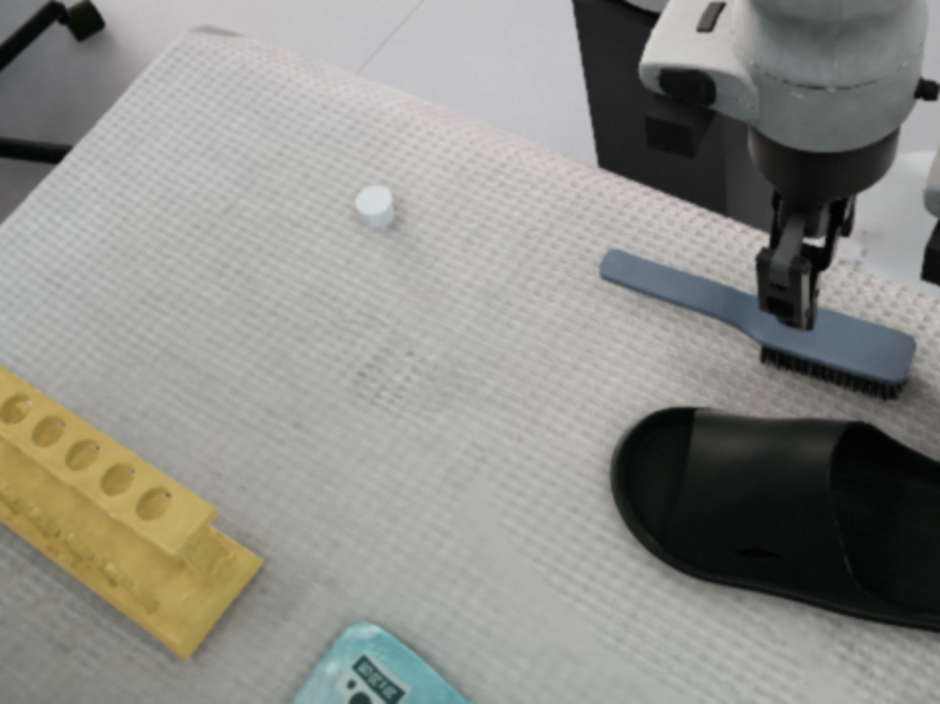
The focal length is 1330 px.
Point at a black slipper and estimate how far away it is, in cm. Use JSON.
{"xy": [849, 536], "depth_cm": 77.7}
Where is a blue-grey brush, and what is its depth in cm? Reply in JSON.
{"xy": [883, 347], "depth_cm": 82.1}
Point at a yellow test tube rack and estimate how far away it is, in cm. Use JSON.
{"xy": [76, 499], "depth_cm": 87.7}
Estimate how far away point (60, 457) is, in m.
0.816
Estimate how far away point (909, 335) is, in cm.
82.3
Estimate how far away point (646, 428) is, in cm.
83.7
